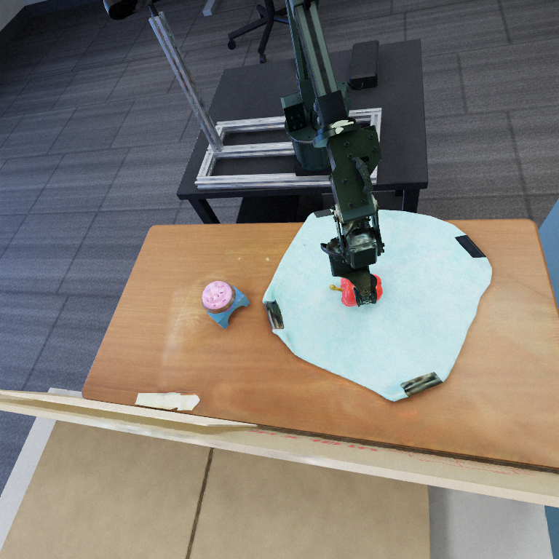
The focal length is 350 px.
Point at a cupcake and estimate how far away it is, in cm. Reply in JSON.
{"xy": [215, 299], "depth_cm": 50.5}
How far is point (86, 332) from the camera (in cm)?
150.9
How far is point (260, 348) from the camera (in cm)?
53.2
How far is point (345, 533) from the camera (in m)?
0.377
